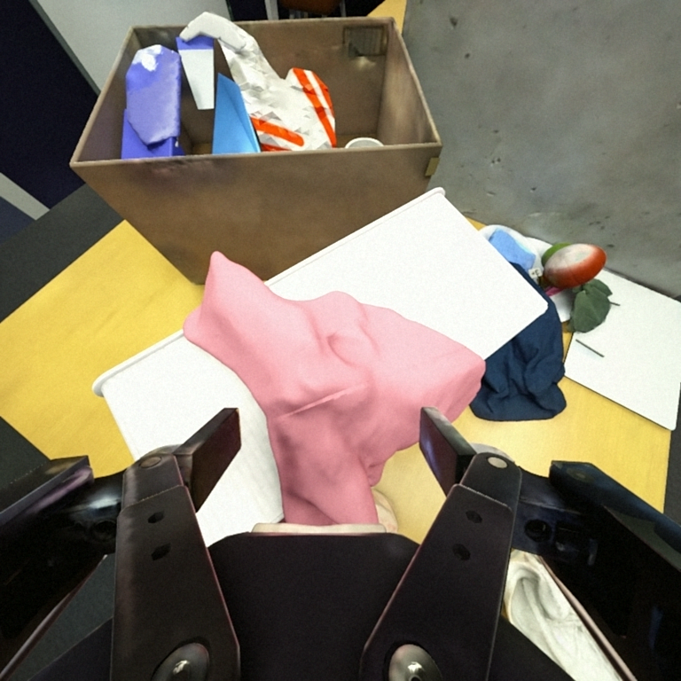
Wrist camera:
Input: How far does the small white plate at (487,230) sit from the blue wedge-shaped block at (228,125) in inches? No need to be exact. Answer in a sentence.
Output: I get 22 inches.
Input: What depth would a depth sensor at the camera report for the blue wedge-shaped block at (228,125) in inches? No need to be exact. Tell me briefly.
Output: Depth: 15 inches.
Input: how much further back is the small white whiteboard at (633,373) compared to the white plastic bag at (292,123)
Answer in inches. No need to be exact. Tell me briefly.
Output: About 3 inches further away.
Input: Looking at this photo, is the pink cloth at (351,391) or the spot at pixel (535,225) farther from where the picture was taken? Answer in a sentence.
Output: The spot at pixel (535,225) sits farther back.
Input: distance from camera to the small white plate at (487,230) in inches? No need to be exact. Tell me briefly.
Output: Close to 22 inches.
Input: Give me the direct distance from the spot at pixel (672,509) to the spot at pixel (199,76). Answer in inches. No need to be exact. Answer in a sentence.
Output: I'd say 83 inches.
